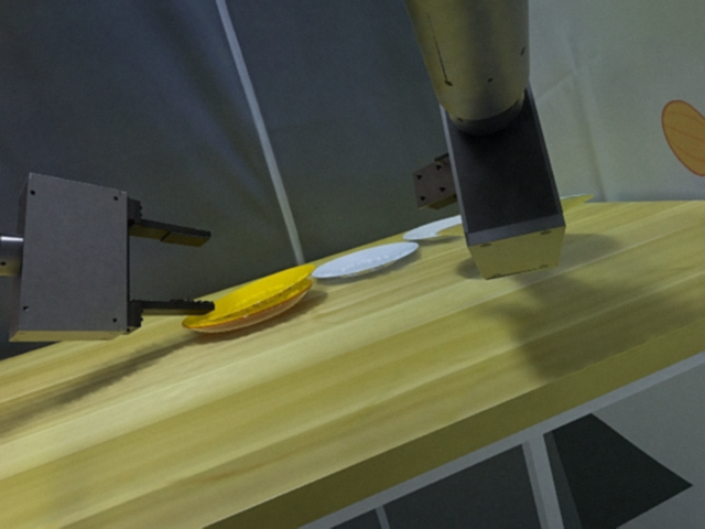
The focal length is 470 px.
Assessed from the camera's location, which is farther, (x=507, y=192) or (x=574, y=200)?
(x=574, y=200)

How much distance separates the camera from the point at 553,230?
0.21 metres

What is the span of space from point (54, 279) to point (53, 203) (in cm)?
7.1

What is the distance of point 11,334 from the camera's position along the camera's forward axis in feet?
1.31

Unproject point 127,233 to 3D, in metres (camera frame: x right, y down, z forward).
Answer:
(-0.224, -0.031, 0.472)

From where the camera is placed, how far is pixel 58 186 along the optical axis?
0.43 metres

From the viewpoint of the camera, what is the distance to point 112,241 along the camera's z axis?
0.45 metres

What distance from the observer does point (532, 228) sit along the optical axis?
0.21 metres

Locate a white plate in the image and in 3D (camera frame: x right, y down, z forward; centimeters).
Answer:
[333,268], at (-2.6, 0.5, 64.6)

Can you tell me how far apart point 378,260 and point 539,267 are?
1.177 feet

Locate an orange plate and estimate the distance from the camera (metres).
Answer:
(286, 304), 0.484 metres

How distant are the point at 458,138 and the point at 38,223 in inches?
14.63

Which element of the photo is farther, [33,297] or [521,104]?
[33,297]

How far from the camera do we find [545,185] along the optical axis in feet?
0.71

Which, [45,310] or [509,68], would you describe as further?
[45,310]

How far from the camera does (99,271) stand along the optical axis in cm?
43.4

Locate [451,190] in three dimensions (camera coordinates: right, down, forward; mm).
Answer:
(64, -48, 306)

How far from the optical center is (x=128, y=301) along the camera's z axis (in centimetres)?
45.1

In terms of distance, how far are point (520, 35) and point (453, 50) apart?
0.088 ft

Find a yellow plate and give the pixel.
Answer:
[258, 295]
